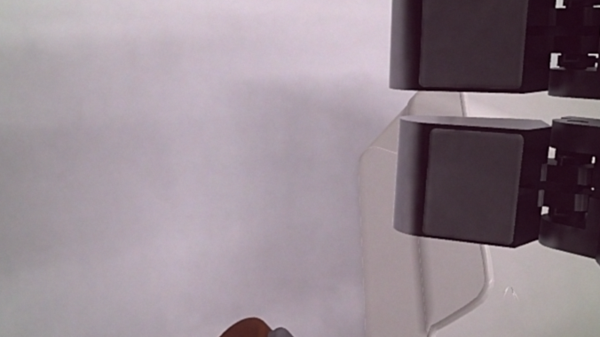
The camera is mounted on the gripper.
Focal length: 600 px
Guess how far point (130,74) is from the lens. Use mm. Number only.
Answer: 280
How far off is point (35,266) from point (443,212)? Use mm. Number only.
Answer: 157
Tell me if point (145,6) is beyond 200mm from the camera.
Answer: yes
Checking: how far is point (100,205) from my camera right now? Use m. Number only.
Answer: 0.246
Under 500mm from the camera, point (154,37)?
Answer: yes
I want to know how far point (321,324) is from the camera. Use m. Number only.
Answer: 0.277
